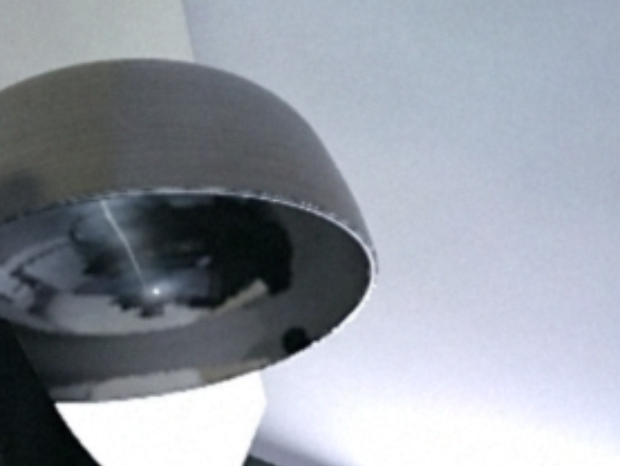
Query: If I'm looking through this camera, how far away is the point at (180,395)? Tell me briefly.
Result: The point at (180,395) lies at roughly 126.1 cm from the camera.
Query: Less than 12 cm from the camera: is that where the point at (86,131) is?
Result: Nope
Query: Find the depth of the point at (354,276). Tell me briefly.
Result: The camera is separated from the point at (354,276) by 26.8 cm.
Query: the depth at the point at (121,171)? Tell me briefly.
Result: From the viewpoint of this photo, the point at (121,171) is 19.0 cm away.
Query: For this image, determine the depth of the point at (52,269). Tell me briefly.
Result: The distance from the camera to the point at (52,269) is 29.7 cm.
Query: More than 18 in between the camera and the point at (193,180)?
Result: Nope
